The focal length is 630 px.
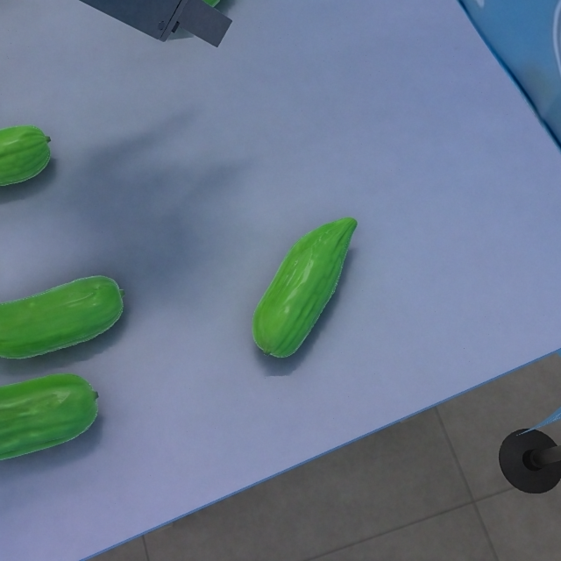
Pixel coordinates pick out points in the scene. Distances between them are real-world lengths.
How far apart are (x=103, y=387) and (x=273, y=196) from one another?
22.2 centimetres

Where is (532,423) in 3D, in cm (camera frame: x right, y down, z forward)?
(49.1, 27.9, 123.5)

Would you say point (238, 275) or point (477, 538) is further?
point (477, 538)

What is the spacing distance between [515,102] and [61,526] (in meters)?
0.55

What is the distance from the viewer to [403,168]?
58.7 centimetres

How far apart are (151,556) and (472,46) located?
98.8cm

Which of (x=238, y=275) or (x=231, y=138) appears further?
(x=231, y=138)

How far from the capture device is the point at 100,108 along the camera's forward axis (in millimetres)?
609

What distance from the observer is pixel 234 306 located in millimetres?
536

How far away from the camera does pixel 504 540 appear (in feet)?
3.80

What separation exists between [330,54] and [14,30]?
1.053 feet

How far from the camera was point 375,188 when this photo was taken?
579 mm

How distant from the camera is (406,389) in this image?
0.51m

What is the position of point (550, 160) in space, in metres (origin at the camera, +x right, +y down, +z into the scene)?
(0.252, -0.112, 0.591)

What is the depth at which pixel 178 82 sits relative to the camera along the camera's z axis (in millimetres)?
620

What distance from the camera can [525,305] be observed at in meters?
0.54

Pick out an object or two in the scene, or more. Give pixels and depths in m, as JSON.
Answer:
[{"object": "green bitter melon", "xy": [287, 292], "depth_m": 0.490}]

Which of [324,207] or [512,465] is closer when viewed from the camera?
[324,207]
